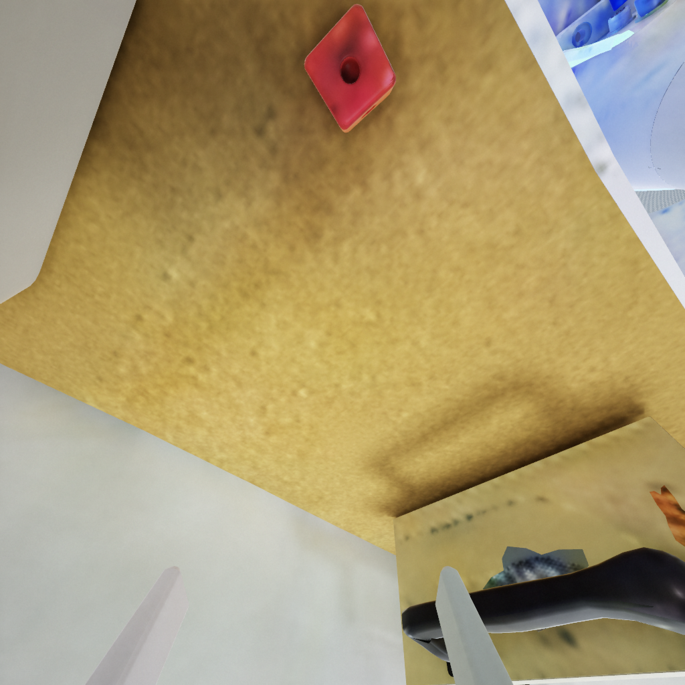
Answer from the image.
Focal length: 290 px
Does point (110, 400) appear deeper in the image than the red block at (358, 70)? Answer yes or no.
yes
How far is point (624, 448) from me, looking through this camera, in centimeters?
27.6 cm
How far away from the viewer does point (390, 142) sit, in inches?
7.0 in
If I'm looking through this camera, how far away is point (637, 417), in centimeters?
29.6 cm
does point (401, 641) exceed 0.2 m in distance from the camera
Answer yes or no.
yes
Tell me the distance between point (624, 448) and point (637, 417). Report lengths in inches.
1.8 in
